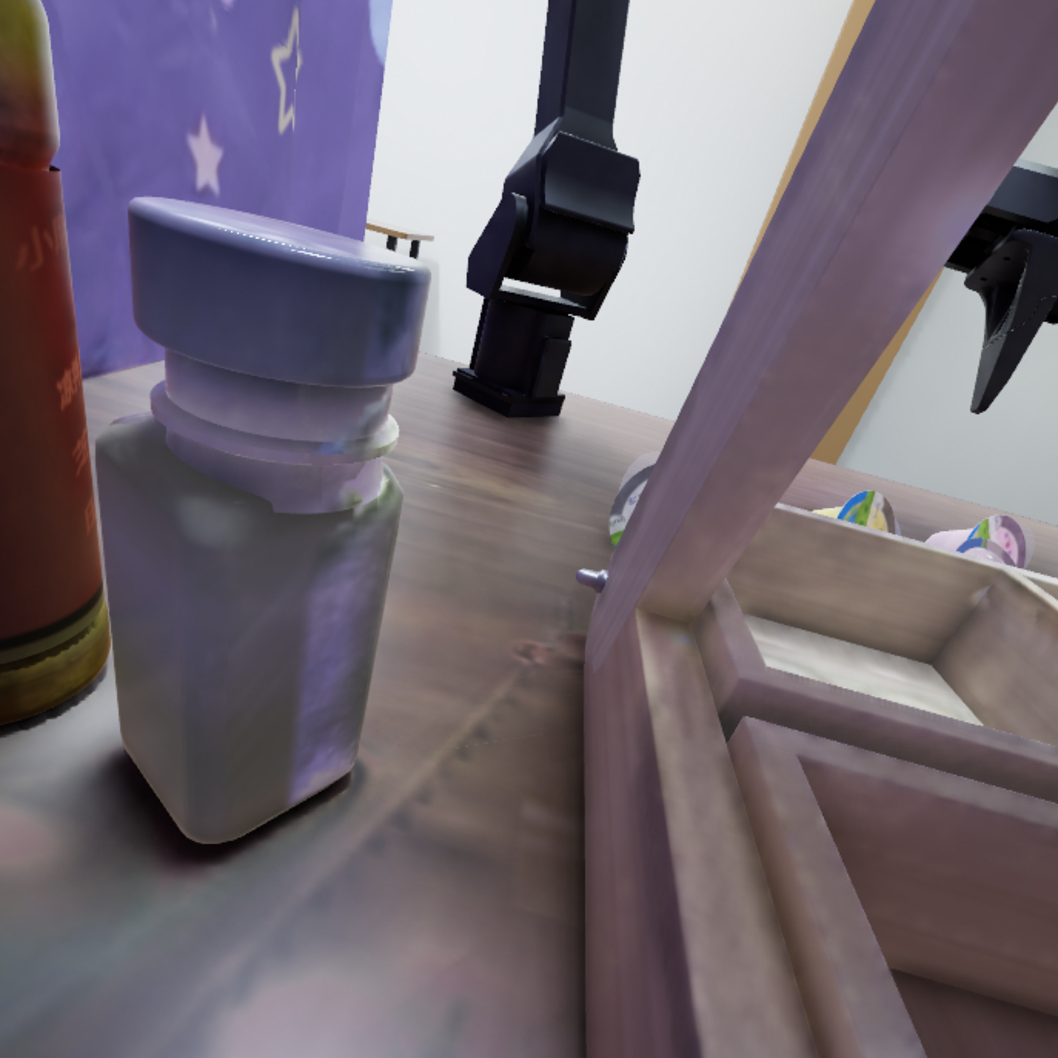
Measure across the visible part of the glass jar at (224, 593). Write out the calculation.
True size ≈ 4.9 cm
Opposite edges: (108, 602), (389, 581)
Apparent size = √((389 − 108)² + (602 − 581)²) = 282 px
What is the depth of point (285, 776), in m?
0.12
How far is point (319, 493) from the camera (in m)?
0.09
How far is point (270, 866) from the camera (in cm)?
11.8
